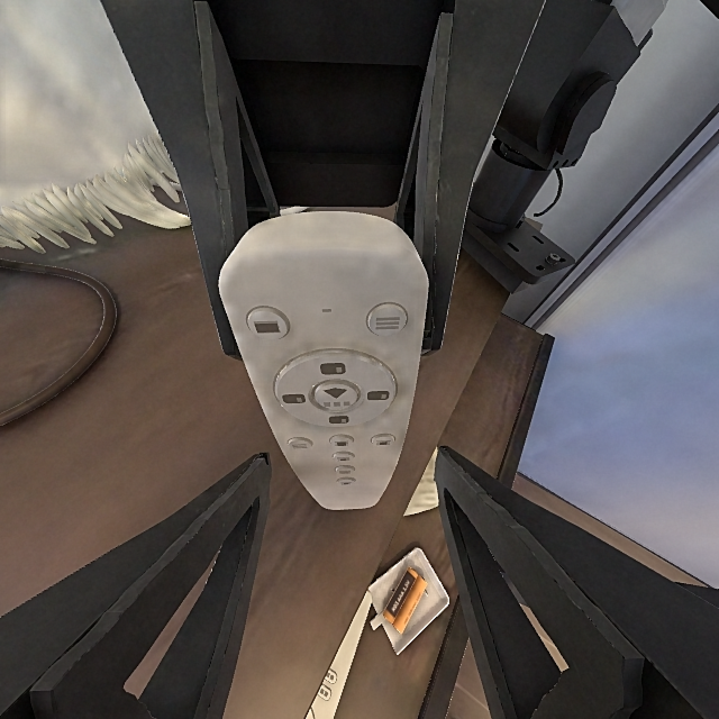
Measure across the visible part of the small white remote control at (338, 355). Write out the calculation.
Actual span ≈ 4.0 cm
Endpoints: (252, 386), (424, 326)
Span in the image = √((424 − 252)² + (386 − 326)²) = 182 px
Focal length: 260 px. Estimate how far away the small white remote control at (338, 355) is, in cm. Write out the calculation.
Depth = focal length × actual span ÷ span in the image = 260 × 4.0 ÷ 182 = 5.7 cm
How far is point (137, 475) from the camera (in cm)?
16.8
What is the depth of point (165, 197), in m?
0.323
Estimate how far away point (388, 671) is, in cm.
22.0
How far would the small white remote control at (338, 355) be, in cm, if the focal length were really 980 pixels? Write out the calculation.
Depth = focal length × actual span ÷ span in the image = 980 × 4.0 ÷ 182 = 21.5 cm
